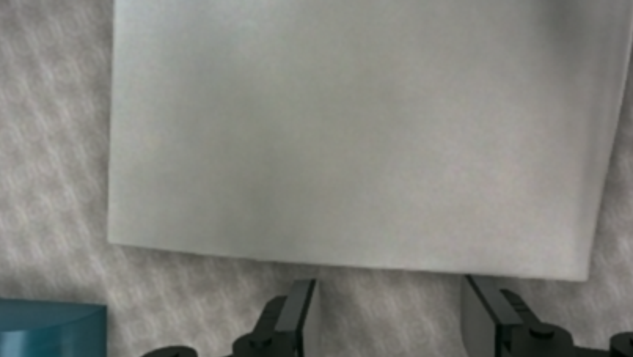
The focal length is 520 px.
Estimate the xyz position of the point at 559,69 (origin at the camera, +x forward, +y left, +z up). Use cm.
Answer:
(13.7, -6.5, 2.9)

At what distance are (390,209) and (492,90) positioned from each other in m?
0.04

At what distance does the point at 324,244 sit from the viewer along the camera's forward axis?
0.15 metres

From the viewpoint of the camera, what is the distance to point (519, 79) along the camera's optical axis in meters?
0.14

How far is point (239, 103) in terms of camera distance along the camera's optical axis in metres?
0.14

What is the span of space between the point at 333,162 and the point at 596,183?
7.2cm

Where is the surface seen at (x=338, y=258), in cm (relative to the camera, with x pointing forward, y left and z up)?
(14.6, -0.6, -2.3)

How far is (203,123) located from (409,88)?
5.7cm

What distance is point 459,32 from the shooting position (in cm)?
13.9

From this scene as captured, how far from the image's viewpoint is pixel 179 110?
147 mm

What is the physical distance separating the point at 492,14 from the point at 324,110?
0.168 feet

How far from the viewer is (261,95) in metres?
0.14

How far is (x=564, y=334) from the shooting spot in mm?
104

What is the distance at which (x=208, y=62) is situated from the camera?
14.5 cm

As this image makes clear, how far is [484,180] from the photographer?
0.463ft

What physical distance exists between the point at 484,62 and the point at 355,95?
36mm

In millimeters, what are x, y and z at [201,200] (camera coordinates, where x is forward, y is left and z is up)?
(148, 32, -6)

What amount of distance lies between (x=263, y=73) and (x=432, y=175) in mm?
54
